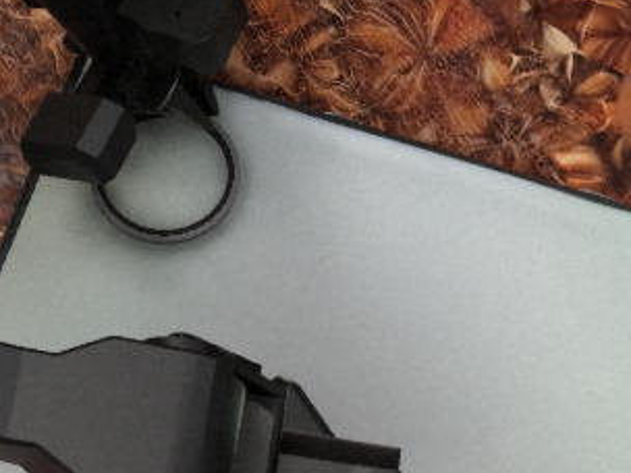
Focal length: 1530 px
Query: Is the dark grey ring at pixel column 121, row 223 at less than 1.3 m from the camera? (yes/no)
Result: yes
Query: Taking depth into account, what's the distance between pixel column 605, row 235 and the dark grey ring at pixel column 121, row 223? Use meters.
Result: 0.297 m
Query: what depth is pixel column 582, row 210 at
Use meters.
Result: 0.952 m
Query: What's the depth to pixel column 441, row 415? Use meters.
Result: 0.896 m
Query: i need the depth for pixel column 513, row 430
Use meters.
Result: 0.896 m
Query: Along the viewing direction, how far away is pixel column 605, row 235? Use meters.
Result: 0.947 m
